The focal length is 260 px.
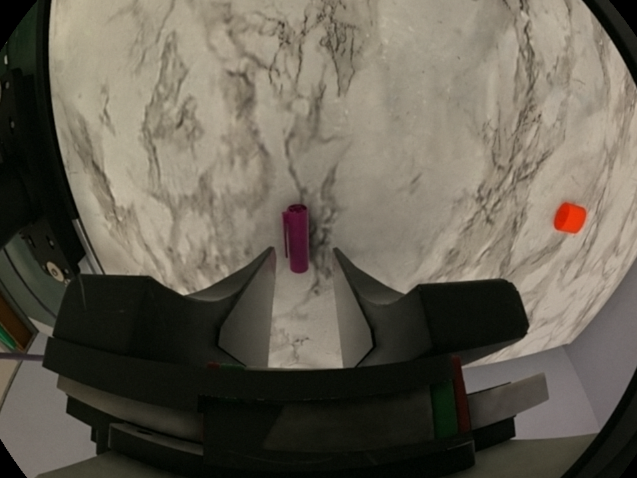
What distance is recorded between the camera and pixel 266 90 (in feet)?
0.38

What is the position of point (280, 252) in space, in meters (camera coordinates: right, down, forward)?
(-0.025, 0.009, 0.174)

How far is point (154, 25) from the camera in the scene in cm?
8.7

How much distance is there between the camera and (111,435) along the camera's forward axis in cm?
1.9

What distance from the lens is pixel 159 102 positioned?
114mm

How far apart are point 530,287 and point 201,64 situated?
0.33m

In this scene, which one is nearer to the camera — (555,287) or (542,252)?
(542,252)

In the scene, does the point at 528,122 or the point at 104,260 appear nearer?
the point at 528,122

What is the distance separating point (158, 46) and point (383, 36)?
4.67 inches

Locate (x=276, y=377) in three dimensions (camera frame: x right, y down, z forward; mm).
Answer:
(-4, 14, 23)

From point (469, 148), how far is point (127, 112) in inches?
8.14

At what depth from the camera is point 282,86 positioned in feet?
0.38

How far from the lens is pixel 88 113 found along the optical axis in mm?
109

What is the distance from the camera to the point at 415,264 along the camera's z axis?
18.1 cm

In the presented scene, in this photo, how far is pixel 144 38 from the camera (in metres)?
0.09

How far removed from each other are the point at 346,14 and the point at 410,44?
0.04m

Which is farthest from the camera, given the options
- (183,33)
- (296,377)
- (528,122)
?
(528,122)
